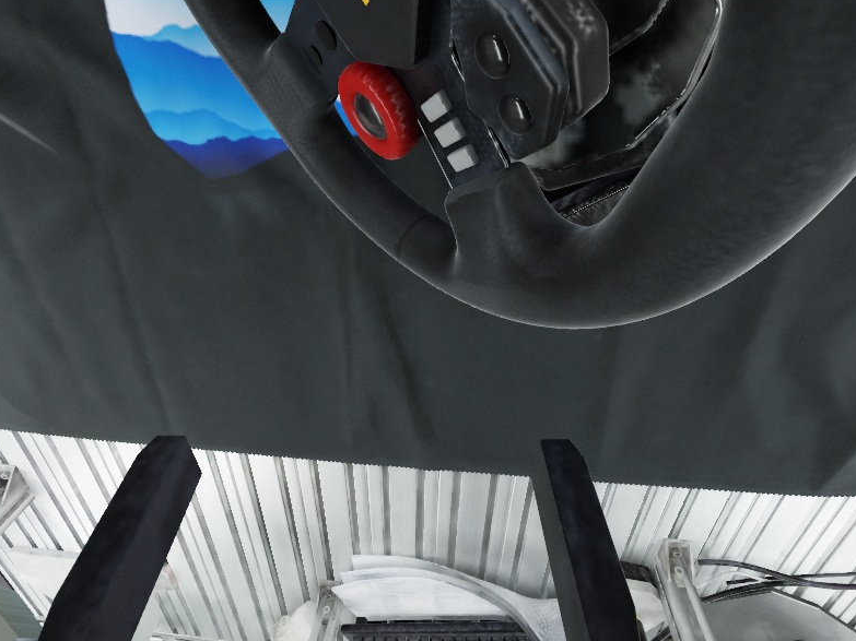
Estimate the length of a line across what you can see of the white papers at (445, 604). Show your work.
Physical size ≈ 23.2 cm
Endpoints: (332, 590), (514, 613)
Size in the image = √((514 − 332)² + (613 − 590)²) = 183 px
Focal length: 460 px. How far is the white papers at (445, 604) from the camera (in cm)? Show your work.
Distance = focal length × physical size / size in the image = 460 × 23.2 / 183 = 58.3 cm
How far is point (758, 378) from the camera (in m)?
0.383
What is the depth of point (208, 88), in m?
0.319
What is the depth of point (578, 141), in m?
0.169
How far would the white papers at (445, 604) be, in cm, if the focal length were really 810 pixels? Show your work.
Distance = focal length × physical size / size in the image = 810 × 23.2 / 183 = 102.7 cm
